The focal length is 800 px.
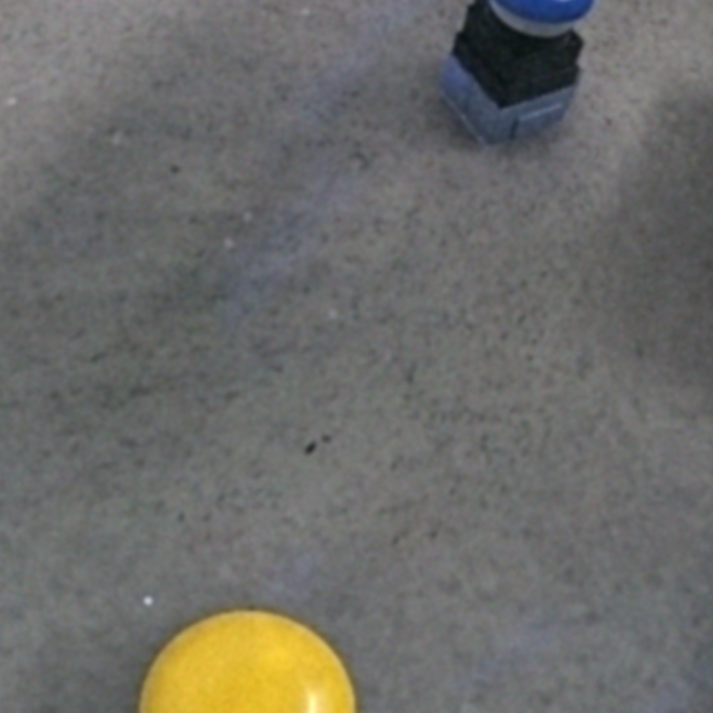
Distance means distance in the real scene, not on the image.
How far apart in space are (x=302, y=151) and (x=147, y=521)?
0.464 ft

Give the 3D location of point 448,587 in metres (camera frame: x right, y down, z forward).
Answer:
(0.027, 0.065, 0.219)

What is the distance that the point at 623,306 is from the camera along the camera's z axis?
266 millimetres

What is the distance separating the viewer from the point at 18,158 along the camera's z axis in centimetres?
26.8

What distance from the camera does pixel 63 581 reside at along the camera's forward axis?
207 mm

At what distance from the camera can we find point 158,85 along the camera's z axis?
28.9 cm

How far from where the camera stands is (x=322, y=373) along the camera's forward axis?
0.799ft

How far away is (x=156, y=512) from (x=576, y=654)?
12.6 centimetres

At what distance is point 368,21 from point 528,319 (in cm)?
14.8

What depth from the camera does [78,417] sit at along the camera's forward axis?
0.749 feet

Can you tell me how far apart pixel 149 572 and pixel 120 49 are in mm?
206

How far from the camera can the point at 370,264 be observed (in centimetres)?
26.2

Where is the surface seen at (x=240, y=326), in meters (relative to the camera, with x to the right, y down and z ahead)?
(-0.036, -0.009, 0.247)

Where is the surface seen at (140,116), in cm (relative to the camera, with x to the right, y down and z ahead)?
(-7.9, -8.9, 28.2)

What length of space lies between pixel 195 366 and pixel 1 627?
3.82 inches

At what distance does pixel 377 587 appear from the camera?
21.7 centimetres

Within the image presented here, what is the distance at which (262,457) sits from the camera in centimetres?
23.0
